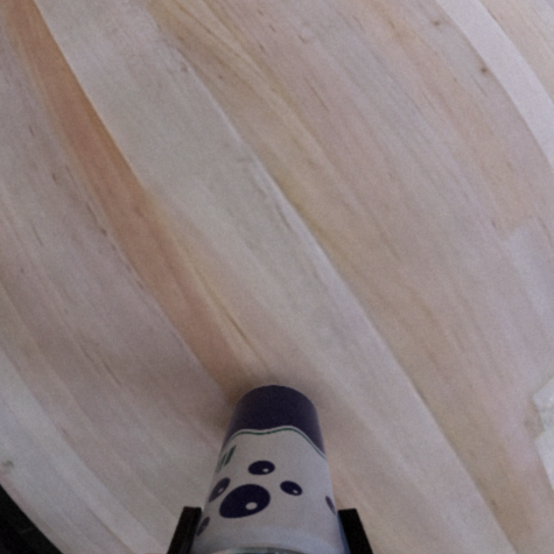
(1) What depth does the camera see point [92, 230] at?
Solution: Close to 22.4 cm.
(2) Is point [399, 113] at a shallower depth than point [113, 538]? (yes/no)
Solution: yes
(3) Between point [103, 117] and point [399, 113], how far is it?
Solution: The distance is about 18.8 cm.
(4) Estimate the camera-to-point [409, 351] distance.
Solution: Roughly 22.5 cm from the viewpoint.
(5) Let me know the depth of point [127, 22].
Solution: The camera is 20.6 cm from point [127, 22].
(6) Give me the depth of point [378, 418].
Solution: It's 23.1 cm away.
